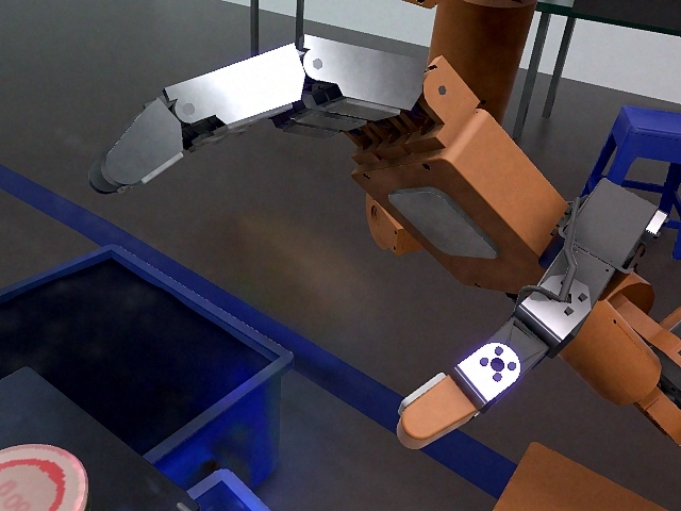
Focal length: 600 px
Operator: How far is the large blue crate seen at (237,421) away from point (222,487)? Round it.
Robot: 0.17 m
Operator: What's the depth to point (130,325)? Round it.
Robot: Looks like 1.20 m.
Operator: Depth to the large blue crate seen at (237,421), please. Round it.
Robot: Roughly 1.10 m from the viewpoint.
